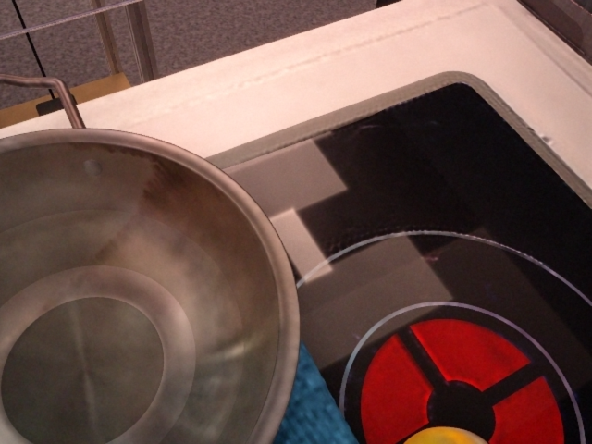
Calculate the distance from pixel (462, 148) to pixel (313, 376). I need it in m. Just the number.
0.097
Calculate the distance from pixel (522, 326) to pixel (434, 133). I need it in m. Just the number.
0.071
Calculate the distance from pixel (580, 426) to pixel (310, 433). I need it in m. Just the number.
0.069
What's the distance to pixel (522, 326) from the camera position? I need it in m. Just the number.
0.155
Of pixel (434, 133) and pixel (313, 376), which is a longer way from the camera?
pixel (434, 133)
